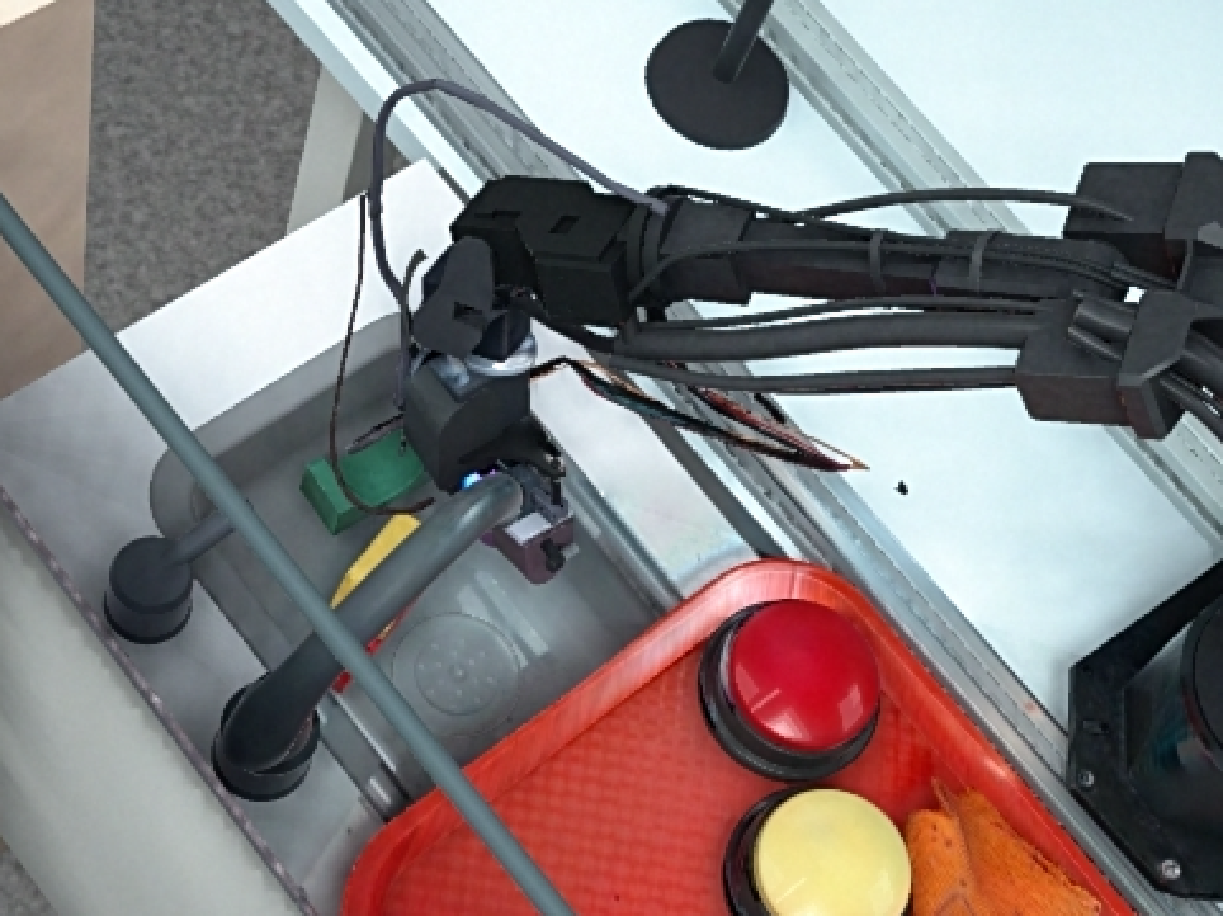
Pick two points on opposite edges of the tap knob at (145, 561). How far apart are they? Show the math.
Real size ≈ 3.5 cm
Opposite edges: (119, 548), (192, 585)
Size in pixels = √((192 − 119)² + (585 − 548)²) = 82 px
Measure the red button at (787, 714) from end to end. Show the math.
Real size ≈ 8.4 cm
Opposite edges: (787, 598), (787, 784)
Size in pixels = 784 − 598 = 186 px
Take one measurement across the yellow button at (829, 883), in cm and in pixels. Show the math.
Real size ≈ 8.5 cm
Opposite edges: (721, 883), (913, 883)
Size in pixels = 913 − 721 = 192 px
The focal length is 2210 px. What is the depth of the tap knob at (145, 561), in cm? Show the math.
Depth = focal length × real size ÷ size in pixels = 2210 × 3.5 ÷ 82 = 94.3 cm
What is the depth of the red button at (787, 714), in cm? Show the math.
Depth = focal length × real size ÷ size in pixels = 2210 × 8.4 ÷ 186 = 99.8 cm
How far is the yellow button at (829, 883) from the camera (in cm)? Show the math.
Depth = focal length × real size ÷ size in pixels = 2210 × 8.5 ÷ 192 = 97.8 cm
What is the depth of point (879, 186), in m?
1.19
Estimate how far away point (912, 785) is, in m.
1.03
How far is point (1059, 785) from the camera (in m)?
1.03
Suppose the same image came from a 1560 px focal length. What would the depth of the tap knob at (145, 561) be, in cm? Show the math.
Depth = focal length × real size ÷ size in pixels = 1560 × 3.5 ÷ 82 = 66.6 cm
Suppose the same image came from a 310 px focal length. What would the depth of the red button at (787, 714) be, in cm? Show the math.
Depth = focal length × real size ÷ size in pixels = 310 × 8.4 ÷ 186 = 14.0 cm
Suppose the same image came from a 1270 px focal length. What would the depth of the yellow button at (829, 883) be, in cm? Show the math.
Depth = focal length × real size ÷ size in pixels = 1270 × 8.5 ÷ 192 = 56.2 cm
